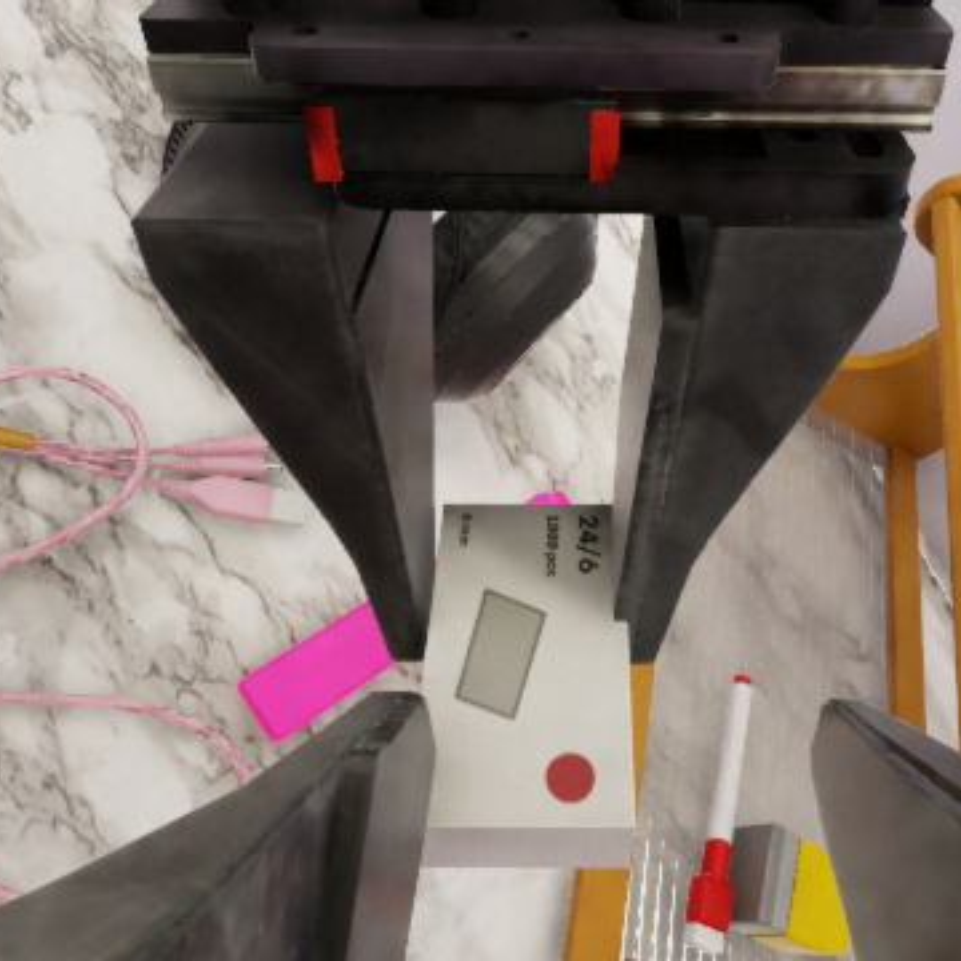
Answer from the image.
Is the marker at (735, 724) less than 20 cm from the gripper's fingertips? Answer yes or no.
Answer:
no
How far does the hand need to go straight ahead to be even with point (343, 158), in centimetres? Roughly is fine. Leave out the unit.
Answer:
2
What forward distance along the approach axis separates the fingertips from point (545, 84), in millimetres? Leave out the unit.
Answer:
20
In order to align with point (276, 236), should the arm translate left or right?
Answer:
left
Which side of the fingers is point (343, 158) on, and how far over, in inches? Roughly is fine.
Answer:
left 1
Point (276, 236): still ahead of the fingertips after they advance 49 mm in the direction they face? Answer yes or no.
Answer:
no
